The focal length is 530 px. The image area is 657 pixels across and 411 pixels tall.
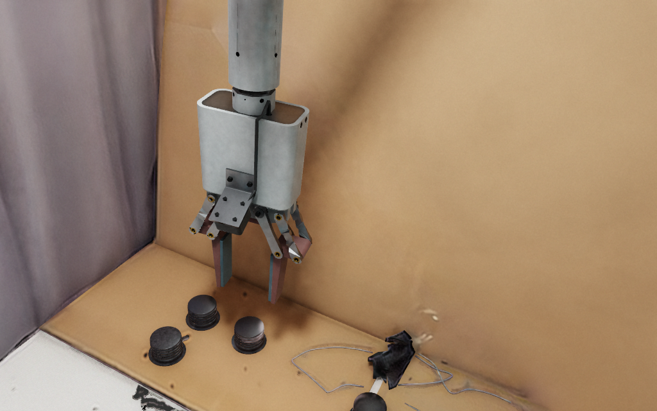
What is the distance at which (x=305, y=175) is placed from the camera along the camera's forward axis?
0.584 meters

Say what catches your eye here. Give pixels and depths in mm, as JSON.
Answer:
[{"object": "black ribbed cylinder", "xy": [165, 352], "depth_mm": 547}, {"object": "thin grey strand", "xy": [438, 382], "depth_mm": 563}]

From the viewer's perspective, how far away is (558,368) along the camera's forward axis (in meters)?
0.530

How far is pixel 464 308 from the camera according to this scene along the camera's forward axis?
0.553 m

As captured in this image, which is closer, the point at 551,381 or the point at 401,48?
the point at 401,48

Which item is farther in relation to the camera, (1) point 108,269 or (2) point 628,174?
(1) point 108,269

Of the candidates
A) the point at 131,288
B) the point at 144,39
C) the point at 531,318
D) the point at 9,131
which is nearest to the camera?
the point at 9,131

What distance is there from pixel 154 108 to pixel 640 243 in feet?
1.742

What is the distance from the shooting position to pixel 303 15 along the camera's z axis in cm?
52.8

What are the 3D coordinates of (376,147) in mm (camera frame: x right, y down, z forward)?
(49, -58, 538)

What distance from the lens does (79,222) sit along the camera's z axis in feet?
1.942

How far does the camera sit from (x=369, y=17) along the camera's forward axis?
0.501 meters

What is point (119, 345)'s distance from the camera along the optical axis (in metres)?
0.571

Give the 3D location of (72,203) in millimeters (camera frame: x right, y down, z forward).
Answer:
(-274, -2, 571)

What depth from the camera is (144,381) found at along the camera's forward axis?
0.536 m

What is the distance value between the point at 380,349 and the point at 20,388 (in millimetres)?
367

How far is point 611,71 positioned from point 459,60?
12.3 centimetres

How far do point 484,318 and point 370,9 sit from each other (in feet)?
1.068
